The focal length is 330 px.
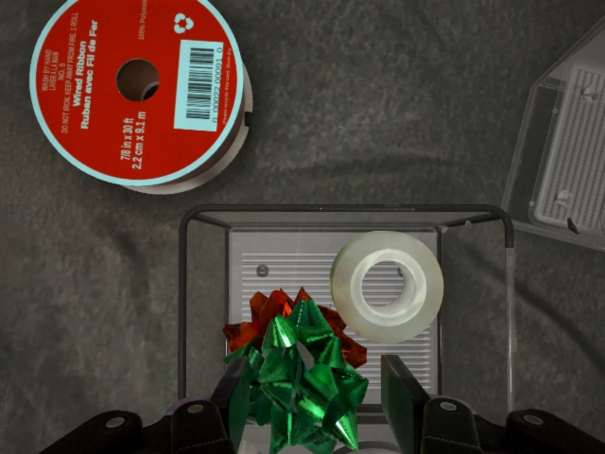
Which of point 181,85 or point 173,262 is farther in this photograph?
point 173,262

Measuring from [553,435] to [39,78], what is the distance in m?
0.23

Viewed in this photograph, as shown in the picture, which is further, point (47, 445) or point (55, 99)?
point (47, 445)

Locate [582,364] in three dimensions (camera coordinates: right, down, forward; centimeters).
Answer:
(15.1, 7.4, 17.7)

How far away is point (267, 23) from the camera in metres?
0.18

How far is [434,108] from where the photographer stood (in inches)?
7.04

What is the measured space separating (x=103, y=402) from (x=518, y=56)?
296 mm

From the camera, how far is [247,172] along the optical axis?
0.18 metres

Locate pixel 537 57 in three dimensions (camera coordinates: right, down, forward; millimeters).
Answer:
(130, -94, 181)

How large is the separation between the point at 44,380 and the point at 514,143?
28.5 centimetres

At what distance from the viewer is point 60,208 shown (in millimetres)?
179

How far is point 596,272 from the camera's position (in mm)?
180

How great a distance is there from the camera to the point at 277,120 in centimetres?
17.7

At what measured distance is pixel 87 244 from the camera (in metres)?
0.18

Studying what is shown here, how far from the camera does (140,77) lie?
17.9 centimetres

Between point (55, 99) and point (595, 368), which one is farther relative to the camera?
point (595, 368)

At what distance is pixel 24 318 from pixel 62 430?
0.06 metres
